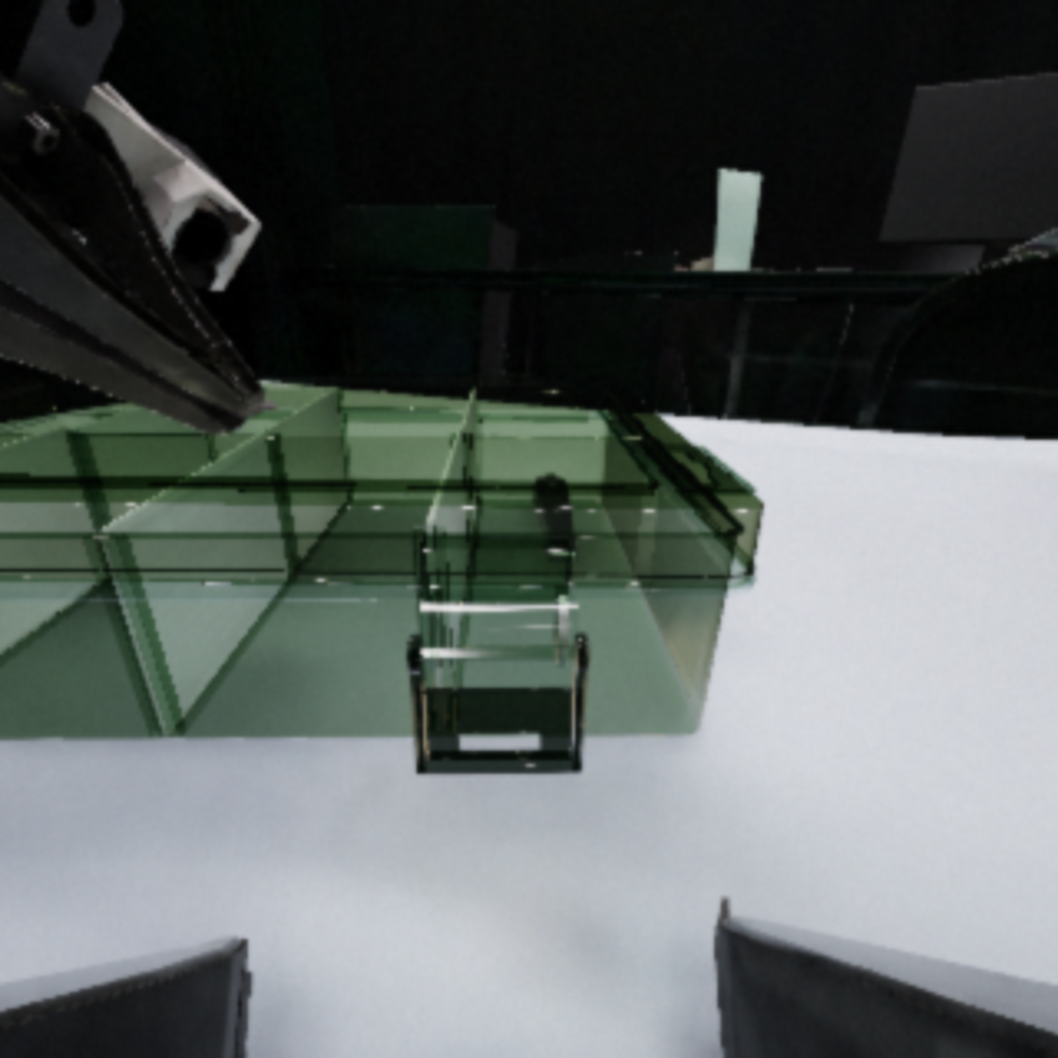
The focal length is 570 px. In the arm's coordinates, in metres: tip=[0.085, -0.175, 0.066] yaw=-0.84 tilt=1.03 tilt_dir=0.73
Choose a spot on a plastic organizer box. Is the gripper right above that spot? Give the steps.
Plastic organizer box: pixel (295, 610)
Going straight down, the gripper lands at: (486, 1038)
Offset right in the image ~ -0.032 m
Offset up in the image ~ 0.042 m
Image right, in the arm's axes = (cos(yaw), sin(yaw)) = (cos(-0.84), sin(-0.84)) = (0.667, -0.745)
Image up, in the arm's axes = (-sin(yaw), cos(yaw)) = (0.745, 0.667)
Move = offset right * image right + offset up * image up = -0.032 * (0.667, -0.745) + 0.042 * (0.745, 0.667) = (0.010, 0.052) m
Target = tip + move = (0.085, -0.175) + (0.010, 0.052) = (0.095, -0.123) m
Length of the move = sqrt(0.010**2 + 0.052**2) = 0.053 m
Lined up (within 0.02 m)? 0.053 >= 0.02, so no
